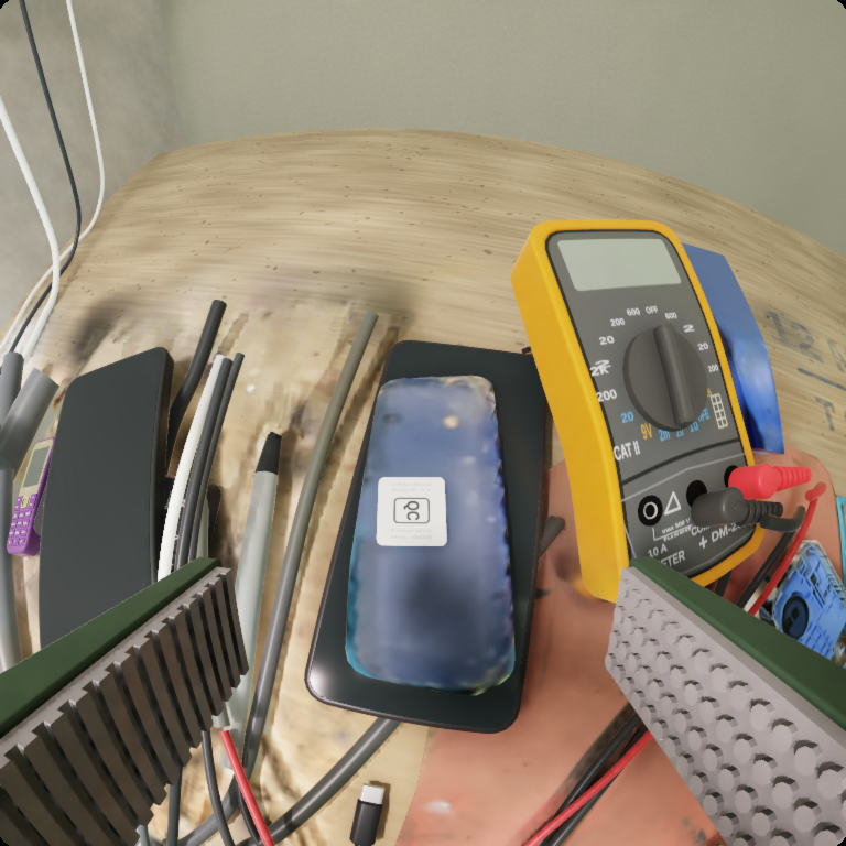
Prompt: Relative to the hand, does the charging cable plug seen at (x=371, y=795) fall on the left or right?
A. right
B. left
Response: B

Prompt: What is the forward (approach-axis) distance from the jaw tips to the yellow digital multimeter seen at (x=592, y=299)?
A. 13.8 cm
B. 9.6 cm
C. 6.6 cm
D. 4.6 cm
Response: C

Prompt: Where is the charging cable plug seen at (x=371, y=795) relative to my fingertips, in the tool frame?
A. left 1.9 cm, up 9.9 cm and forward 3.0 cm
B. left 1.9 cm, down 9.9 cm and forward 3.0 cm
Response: B

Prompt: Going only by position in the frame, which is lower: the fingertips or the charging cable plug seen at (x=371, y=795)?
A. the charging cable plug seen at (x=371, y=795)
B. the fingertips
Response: A

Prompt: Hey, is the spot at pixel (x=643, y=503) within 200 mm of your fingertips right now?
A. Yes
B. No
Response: A

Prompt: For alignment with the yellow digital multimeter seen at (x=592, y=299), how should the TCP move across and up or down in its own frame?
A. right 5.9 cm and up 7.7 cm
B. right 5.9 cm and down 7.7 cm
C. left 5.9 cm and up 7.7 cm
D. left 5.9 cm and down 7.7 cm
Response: A

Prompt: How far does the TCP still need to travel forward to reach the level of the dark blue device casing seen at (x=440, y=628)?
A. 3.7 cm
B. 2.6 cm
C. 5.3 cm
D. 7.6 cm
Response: C

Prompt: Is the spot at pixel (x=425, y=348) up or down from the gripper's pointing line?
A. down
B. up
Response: B

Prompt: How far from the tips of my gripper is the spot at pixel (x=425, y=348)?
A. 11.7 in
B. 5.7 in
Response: B

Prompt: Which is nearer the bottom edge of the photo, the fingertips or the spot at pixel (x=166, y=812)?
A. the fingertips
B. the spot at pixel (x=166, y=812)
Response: B

